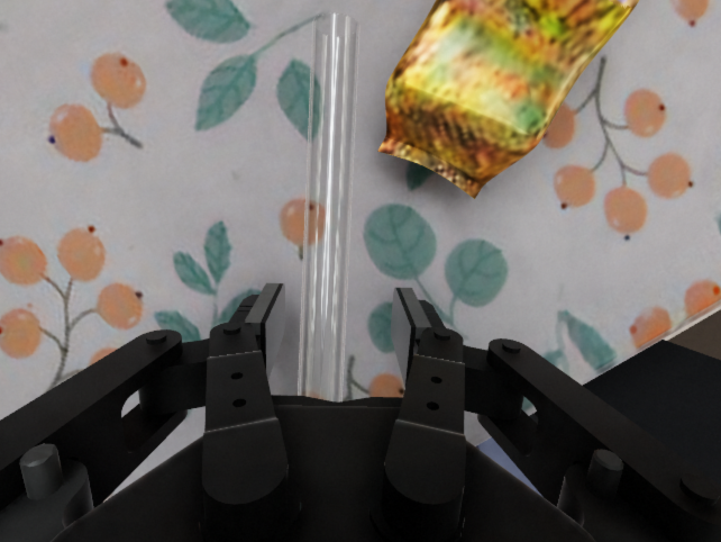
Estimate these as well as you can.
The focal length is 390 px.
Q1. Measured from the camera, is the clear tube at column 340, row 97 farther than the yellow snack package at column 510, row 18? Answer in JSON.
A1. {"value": true}

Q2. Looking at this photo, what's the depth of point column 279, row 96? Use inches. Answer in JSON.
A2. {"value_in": 7}

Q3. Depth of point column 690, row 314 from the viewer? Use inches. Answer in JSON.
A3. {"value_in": 7}

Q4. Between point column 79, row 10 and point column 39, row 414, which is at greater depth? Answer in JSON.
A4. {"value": "point column 79, row 10"}

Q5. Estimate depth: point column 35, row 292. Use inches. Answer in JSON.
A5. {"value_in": 7}

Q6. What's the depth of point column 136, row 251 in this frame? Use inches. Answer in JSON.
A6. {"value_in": 7}

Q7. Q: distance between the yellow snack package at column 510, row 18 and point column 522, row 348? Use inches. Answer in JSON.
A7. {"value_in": 4}

